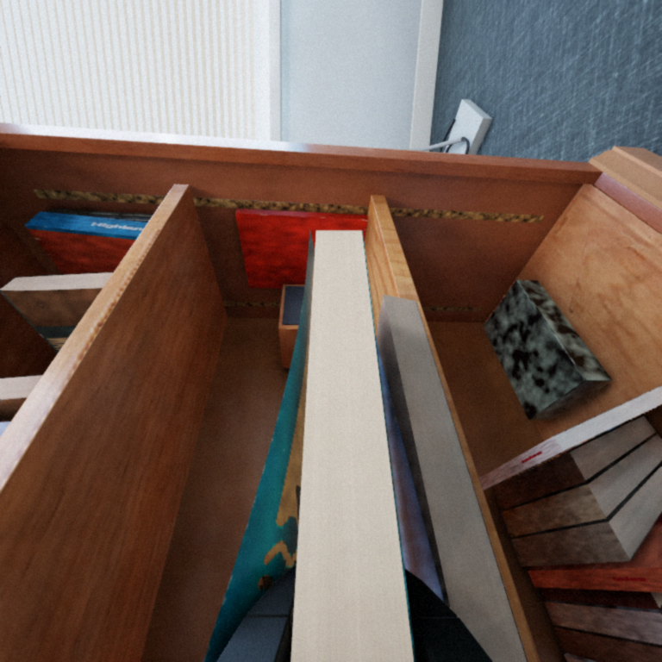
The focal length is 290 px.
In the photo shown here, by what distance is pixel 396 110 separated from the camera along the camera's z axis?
1.305 metres

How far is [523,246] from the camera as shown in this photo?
569 millimetres

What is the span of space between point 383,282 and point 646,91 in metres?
0.554

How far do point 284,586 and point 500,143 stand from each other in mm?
1091

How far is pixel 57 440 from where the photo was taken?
0.221 m

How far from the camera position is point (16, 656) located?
192 mm

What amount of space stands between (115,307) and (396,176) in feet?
1.377

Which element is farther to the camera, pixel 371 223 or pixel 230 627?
pixel 371 223

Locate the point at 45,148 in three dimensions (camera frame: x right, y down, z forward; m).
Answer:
(-0.385, -0.246, 0.394)

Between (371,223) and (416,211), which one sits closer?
(371,223)

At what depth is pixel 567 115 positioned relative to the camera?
0.620 meters

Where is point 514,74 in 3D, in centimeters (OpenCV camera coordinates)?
(49.2, -68.9, 78.6)

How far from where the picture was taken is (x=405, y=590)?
0.077 metres

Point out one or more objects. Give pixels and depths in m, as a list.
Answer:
- white book (529, 459): 0.323 m
- paperback book (318, 466): 0.095 m
- mottled gray-green book (545, 356): 0.493 m

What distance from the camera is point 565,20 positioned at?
630 millimetres

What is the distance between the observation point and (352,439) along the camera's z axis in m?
0.100

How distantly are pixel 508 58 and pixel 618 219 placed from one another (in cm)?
71.1
